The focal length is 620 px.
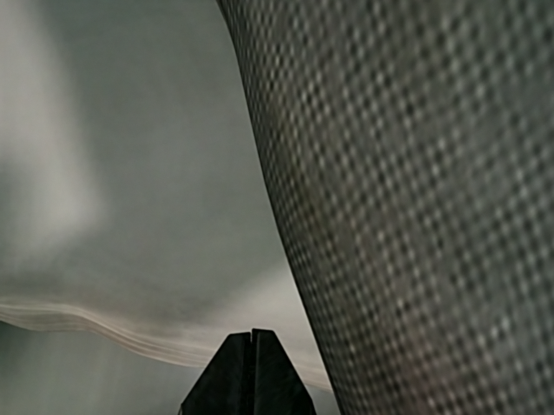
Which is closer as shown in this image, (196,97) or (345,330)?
(345,330)

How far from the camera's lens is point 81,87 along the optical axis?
262 millimetres

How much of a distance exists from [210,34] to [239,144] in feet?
0.161

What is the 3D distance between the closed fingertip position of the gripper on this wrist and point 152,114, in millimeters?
179

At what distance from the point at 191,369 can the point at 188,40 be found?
0.496 metres

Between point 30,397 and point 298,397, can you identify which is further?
point 30,397

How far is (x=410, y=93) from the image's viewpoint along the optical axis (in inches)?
1.75

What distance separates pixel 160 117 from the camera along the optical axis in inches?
10.48

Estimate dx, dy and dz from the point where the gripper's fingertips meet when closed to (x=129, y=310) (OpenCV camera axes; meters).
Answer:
(-0.060, 0.022, 0.165)

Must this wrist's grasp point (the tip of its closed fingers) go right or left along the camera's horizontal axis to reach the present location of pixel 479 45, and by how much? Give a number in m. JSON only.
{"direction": "right", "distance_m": 0.017}

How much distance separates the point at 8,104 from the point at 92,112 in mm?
34

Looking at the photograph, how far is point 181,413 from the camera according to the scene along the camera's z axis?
8.4 centimetres

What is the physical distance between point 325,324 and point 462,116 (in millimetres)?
33

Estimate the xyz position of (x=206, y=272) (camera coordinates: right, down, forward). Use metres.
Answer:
(-0.030, 0.028, 0.270)

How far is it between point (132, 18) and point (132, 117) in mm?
42

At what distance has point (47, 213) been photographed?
26.1cm

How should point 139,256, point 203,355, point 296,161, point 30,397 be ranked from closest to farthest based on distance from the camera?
point 296,161, point 139,256, point 203,355, point 30,397

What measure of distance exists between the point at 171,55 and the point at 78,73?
0.129 feet

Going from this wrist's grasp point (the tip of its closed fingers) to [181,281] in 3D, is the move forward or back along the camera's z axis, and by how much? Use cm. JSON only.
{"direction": "forward", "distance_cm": 16.3}

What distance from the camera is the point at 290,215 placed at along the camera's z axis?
68 mm

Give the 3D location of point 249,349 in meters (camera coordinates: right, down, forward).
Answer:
(-0.004, 0.023, 0.100)

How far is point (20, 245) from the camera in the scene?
0.848 ft

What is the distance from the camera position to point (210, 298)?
0.270 m

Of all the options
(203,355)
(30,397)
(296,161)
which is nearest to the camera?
(296,161)

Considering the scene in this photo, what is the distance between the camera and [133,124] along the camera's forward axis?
10.44 inches

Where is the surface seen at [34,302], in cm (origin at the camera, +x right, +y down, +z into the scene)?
(-10.8, 4.2, 27.7)
